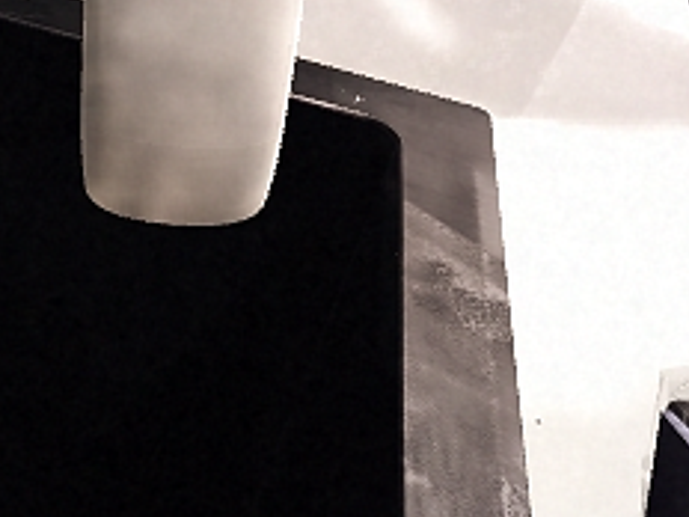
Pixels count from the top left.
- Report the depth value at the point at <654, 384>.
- 410 mm
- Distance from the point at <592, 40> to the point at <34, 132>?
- 204 mm
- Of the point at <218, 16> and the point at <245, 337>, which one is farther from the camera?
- the point at <245, 337>
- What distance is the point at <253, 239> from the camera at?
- 495 mm
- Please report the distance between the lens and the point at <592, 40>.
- 567 mm
